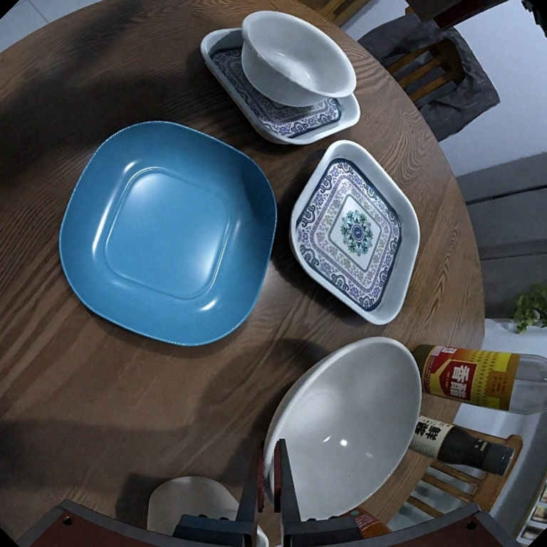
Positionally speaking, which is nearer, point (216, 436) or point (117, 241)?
point (117, 241)

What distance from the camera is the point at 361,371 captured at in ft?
0.611

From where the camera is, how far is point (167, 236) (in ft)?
0.521

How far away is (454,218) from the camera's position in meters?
0.370

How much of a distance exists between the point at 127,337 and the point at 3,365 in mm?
105

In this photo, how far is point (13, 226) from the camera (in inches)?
4.30

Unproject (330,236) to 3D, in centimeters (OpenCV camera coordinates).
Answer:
(5.0, -3.2, 22.0)

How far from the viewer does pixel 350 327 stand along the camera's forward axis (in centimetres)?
23.2

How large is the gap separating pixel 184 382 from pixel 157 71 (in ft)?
0.834

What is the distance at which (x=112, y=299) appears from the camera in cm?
13.4

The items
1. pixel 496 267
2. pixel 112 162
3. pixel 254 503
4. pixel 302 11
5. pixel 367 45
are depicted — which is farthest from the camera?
pixel 496 267

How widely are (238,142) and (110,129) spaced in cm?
10.5

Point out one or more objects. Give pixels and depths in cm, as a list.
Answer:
- patterned square plate (367, 269): 23.9 cm
- small white bowl (299, 47): 19.6 cm
- blue square dish (162, 266): 15.6 cm
- dark soy sauce bottle (438, 439): 18.9 cm

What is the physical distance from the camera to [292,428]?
0.174 meters

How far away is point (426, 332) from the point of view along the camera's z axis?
11.77 inches

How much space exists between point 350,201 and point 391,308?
0.113 m

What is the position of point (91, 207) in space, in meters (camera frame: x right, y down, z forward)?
(-0.114, -0.041, 0.130)

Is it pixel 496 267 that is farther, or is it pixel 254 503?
pixel 496 267
